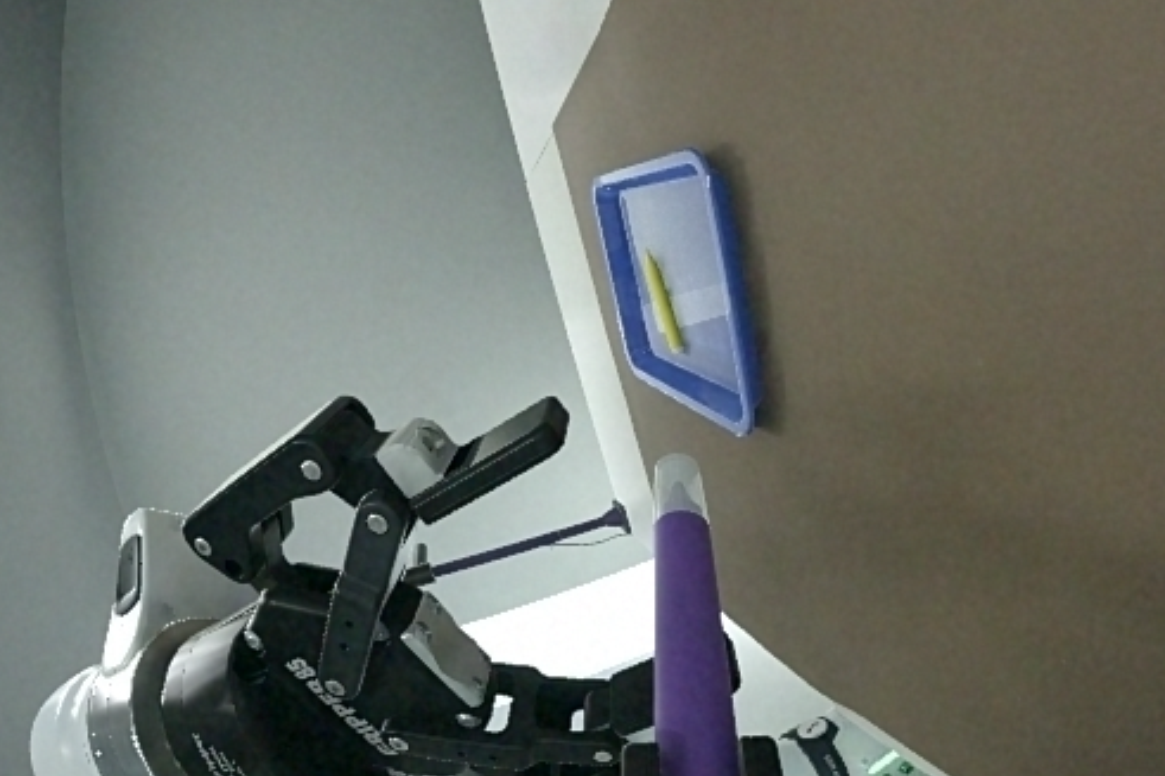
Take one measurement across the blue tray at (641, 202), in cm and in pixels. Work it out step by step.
Real span ≈ 26.3 cm
Opposite edges: (652, 159), (707, 417)
Span in pixels = √((707 - 652)² + (417 - 159)²) = 264 px
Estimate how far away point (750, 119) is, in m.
0.46
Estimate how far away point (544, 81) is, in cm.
99.9
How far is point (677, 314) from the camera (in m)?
0.71
